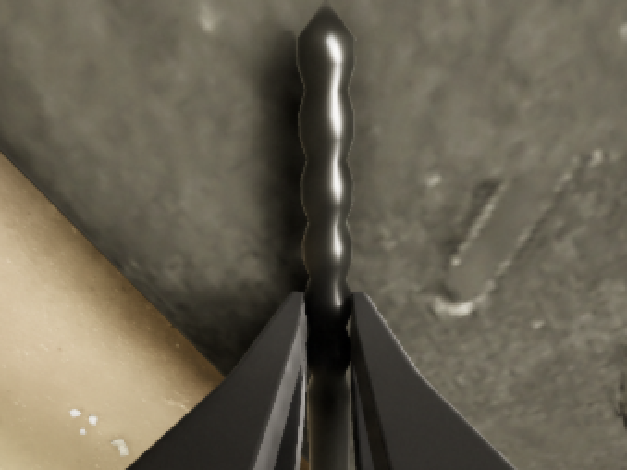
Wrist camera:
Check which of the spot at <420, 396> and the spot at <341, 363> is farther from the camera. the spot at <341, 363>
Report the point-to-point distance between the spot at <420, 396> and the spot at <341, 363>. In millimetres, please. 40mm
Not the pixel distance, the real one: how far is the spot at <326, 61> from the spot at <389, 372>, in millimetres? 49mm
